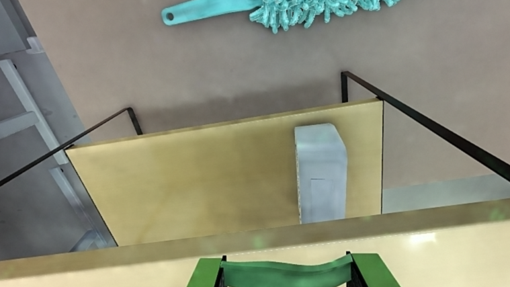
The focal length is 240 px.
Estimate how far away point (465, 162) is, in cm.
49.0
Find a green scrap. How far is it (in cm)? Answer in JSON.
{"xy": [287, 275], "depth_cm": 6.6}
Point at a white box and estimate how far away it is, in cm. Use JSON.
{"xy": [311, 147], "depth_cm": 22.9}
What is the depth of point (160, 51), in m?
0.410
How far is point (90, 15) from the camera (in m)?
0.389
